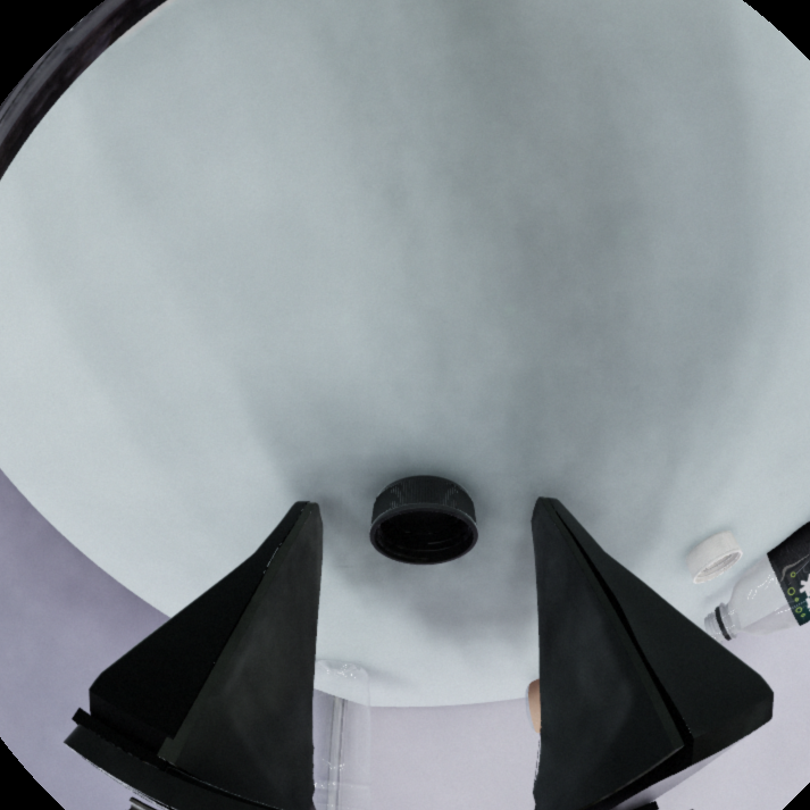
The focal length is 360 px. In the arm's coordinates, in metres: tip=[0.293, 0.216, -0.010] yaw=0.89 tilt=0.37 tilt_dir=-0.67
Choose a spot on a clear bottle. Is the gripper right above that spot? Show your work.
Clear bottle: at (757, 603)
Spot straight below the gripper: (427, 517)
Offset right in the picture ~ 0.220 m
Offset up in the picture ~ -0.096 m
Picture right, in the arm's axes = (cos(yaw), sin(yaw)) = (cos(0.89), sin(0.89)) = (0.629, 0.777)
Picture up, in the arm's axes = (-sin(yaw), cos(yaw)) = (-0.777, 0.629)
Move = offset right * picture right + offset up * picture up = 0.220 * (0.629, 0.777) + (-0.096) * (-0.777, 0.629) = (0.213, 0.111) m
Target = tip + move = (0.293, 0.216) + (0.213, 0.111) = (0.506, 0.327) m
Distance to move = sqrt(0.213**2 + 0.111**2) = 0.240 m
Lined up (within 0.02 m)? 0.240 >= 0.02, so no
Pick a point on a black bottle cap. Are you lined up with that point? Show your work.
Black bottle cap: at (440, 515)
Spot straight below the gripper: (427, 517)
Offset right in the picture ~ 0.004 m
Offset up in the picture ~ 0.001 m
Picture right, in the arm's axes = (cos(yaw), sin(yaw)) = (cos(0.89), sin(0.89)) = (0.629, 0.777)
Picture up, in the arm's axes = (-sin(yaw), cos(yaw)) = (-0.777, 0.629)
Move = offset right * picture right + offset up * picture up = 0.004 * (0.629, 0.777) + 0.001 * (-0.777, 0.629) = (0.002, 0.004) m
Target = tip + move = (0.293, 0.216) + (0.002, 0.004) = (0.295, 0.220) m
Distance to move = sqrt(0.002**2 + 0.004**2) = 0.004 m
Lined up (within 0.02 m)? 0.004 < 0.02, so yes
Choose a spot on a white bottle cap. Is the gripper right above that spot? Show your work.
White bottle cap: at (711, 548)
Spot straight below the gripper: (427, 517)
Offset right in the picture ~ 0.136 m
Offset up in the picture ~ -0.036 m
Picture right, in the arm's axes = (cos(yaw), sin(yaw)) = (cos(0.89), sin(0.89)) = (0.629, 0.777)
Picture up, in the arm's axes = (-sin(yaw), cos(yaw)) = (-0.777, 0.629)
Move = offset right * picture right + offset up * picture up = 0.136 * (0.629, 0.777) + (-0.036) * (-0.777, 0.629) = (0.114, 0.083) m
Target = tip + move = (0.293, 0.216) + (0.114, 0.083) = (0.407, 0.299) m
Distance to move = sqrt(0.114**2 + 0.083**2) = 0.141 m
Lined up (within 0.02 m)? 0.141 >= 0.02, so no
